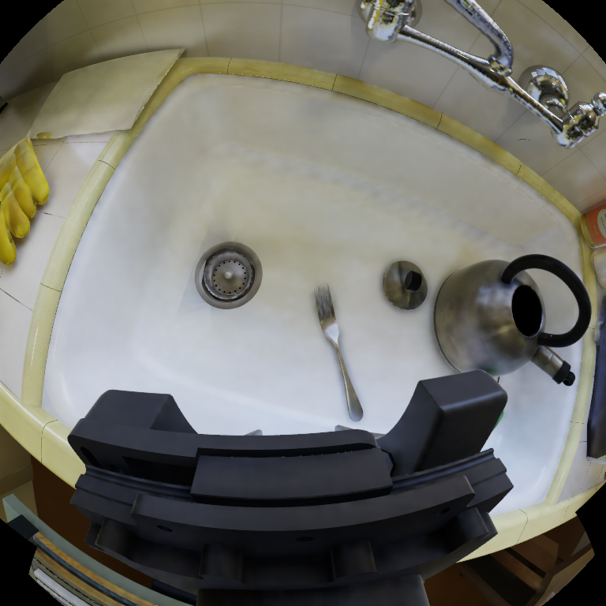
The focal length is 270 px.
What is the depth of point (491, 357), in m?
0.291
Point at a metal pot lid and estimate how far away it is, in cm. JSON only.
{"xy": [409, 294], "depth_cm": 38.6}
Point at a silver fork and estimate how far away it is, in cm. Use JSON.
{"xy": [353, 412], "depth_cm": 36.2}
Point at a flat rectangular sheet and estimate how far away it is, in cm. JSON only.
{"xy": [99, 87], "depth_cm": 21.9}
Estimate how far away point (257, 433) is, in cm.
12.9
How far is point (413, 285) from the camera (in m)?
0.360
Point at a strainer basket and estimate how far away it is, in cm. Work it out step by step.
Position in the image: (232, 269)
Opposite edges: (210, 293), (246, 257)
Size in pixels = √((246 − 210)² + (293 − 257)²) = 51 px
Physical size ≈ 7.6 cm
Distance from the camera = focal length × physical size / size in pixels = 270 × 7.6 / 51 = 40.2 cm
